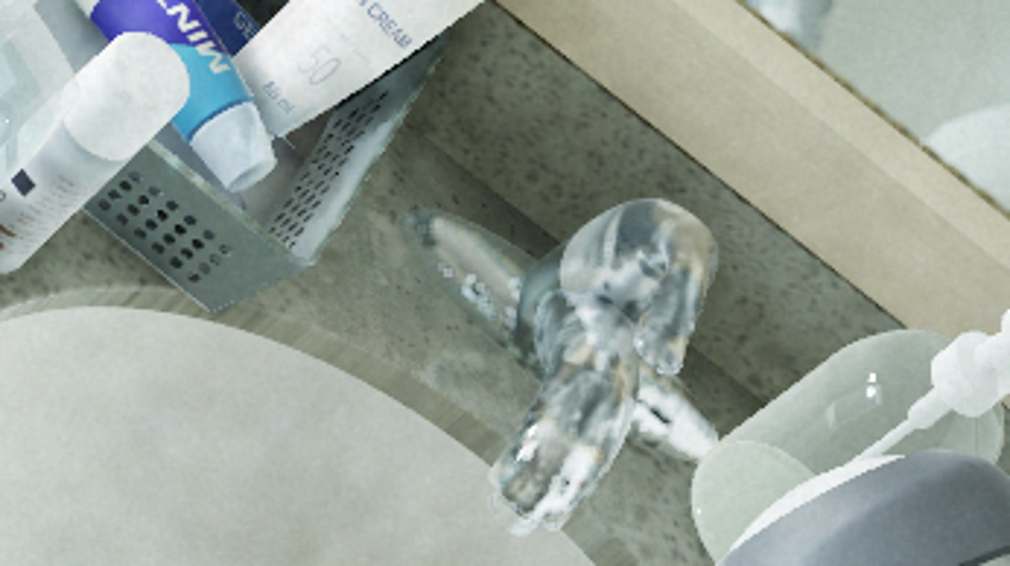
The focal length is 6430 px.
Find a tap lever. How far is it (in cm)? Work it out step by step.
Pixel: (661, 243)
Opposite edges: (618, 312), (699, 218)
Size in pixels = sqrt((699 - 618)^2 + (312 - 218)^2) = 124 px
Actual size: about 4.8 cm
Distance from the camera = focal length * actual size / size in pixels = 6430 * 4.8 / 124 = 248.9 cm
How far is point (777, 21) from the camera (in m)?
2.454
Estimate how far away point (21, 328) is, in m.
2.441
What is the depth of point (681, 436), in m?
2.528
